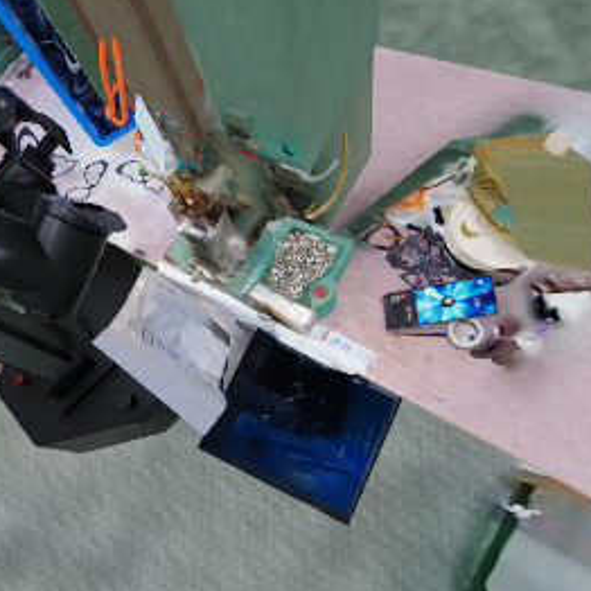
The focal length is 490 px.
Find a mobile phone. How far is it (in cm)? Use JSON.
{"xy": [483, 294], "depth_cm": 86.3}
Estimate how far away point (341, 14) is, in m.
0.598
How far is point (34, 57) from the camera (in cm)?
93.7
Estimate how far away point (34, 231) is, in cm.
49.9
